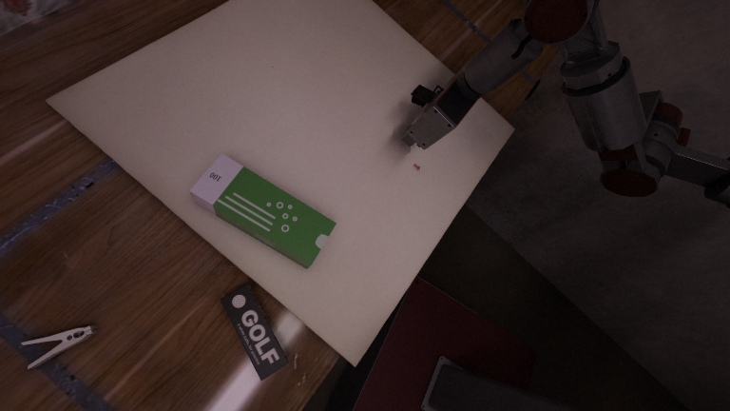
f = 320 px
1. Distance from camera to the surface at (x=163, y=300): does it exceed 300 mm?
(A) Yes
(B) No
(A) Yes
2. For the white clip seen at (x=72, y=339) and the surface at (x=144, y=36), whose distance to the camera is larger?
(A) the surface at (x=144, y=36)
(B) the white clip seen at (x=72, y=339)
(A) the surface at (x=144, y=36)
3. Compared to the green package seen at (x=254, y=209), how much farther from the lens is the surface at (x=672, y=314)?
(A) 569 mm
(B) 894 mm
(C) 362 mm
(B) 894 mm
